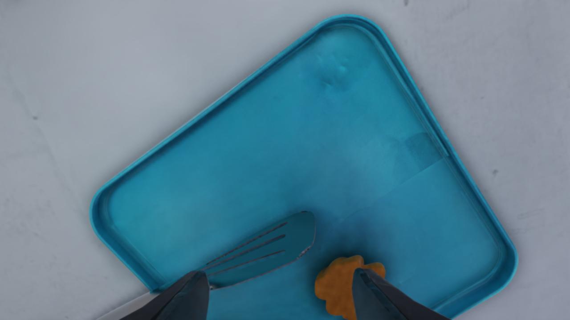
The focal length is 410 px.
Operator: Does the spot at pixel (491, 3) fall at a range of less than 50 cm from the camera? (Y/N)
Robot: Y
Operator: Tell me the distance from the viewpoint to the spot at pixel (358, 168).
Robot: 22.5 cm
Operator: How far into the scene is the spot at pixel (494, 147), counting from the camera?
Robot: 22.7 cm
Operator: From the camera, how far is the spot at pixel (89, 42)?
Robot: 20.6 cm
